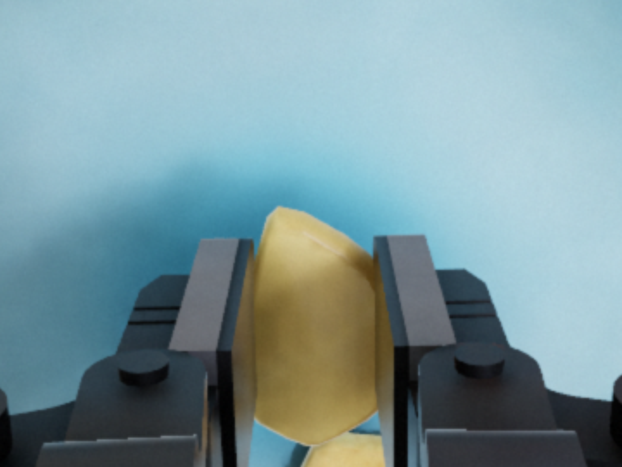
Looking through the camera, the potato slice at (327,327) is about 0.159 m away.
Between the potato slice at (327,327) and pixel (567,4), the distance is 0.063 m.
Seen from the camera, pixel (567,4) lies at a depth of 0.180 m.
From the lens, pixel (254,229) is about 0.200 m away.
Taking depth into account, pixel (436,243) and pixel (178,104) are 0.049 m apart.
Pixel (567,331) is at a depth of 0.206 m.
